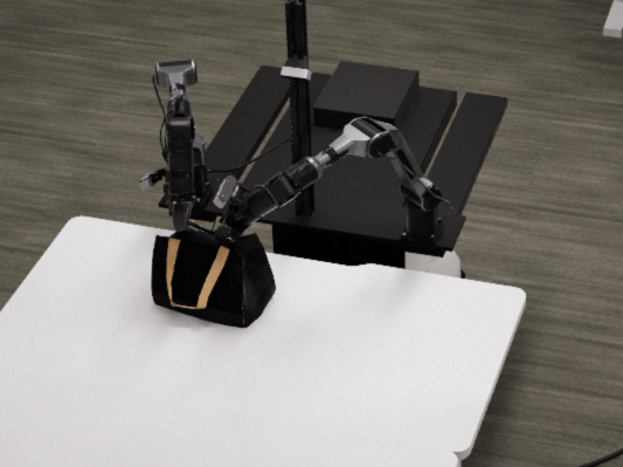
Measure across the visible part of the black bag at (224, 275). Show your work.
Real size ≈ 30.0 cm
Opposite edges: (152, 261), (275, 286)
Size in pixels = √((275 − 152)² + (286 − 261)²) = 126 px
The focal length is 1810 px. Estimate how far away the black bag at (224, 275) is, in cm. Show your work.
Distance from the camera = focal length × real size / size in pixels = 1810 × 30.0 / 126 = 431.0 cm
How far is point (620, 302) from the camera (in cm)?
550.3
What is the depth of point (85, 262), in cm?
445.7
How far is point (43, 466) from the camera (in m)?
3.86
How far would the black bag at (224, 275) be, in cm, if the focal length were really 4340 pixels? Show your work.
Distance from the camera = focal length × real size / size in pixels = 4340 × 30.0 / 126 = 1033.3 cm
